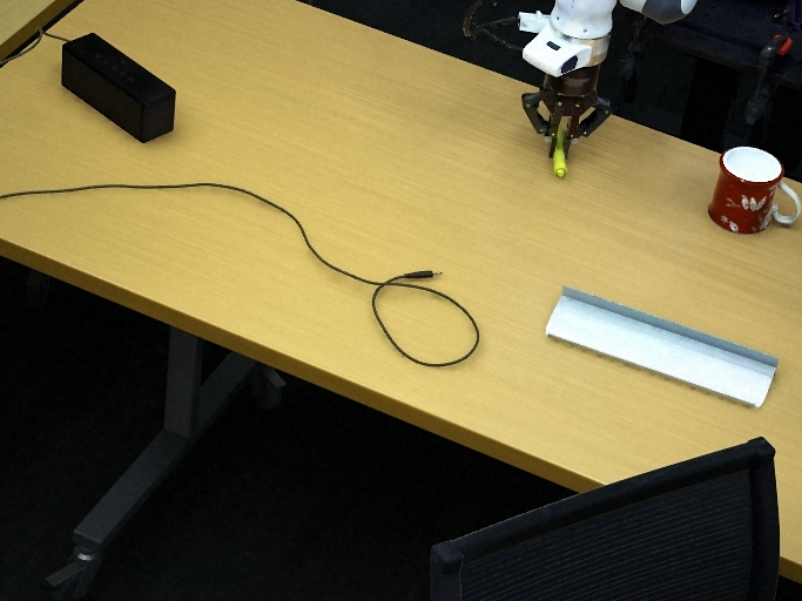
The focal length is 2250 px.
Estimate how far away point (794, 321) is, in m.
3.073
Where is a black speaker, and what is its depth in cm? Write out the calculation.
Location: (101, 66)
Endpoints: (62, 46), (173, 127)
Size in pixels = √((173 - 62)² + (127 - 46)²) = 137 px
Real size ≈ 20.1 cm
Distance = focal length · real size / size in pixels = 2250 · 20.1 / 137 = 330.1 cm
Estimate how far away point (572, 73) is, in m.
3.174
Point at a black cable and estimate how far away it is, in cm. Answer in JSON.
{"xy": [423, 274], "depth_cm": 303.5}
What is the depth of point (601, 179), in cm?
327.7
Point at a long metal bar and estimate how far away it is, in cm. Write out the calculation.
Location: (645, 342)
Endpoints: (554, 309), (770, 384)
Size in pixels = √((770 - 554)² + (384 - 309)²) = 229 px
Real size ≈ 30.2 cm
Distance = focal length · real size / size in pixels = 2250 · 30.2 / 229 = 296.7 cm
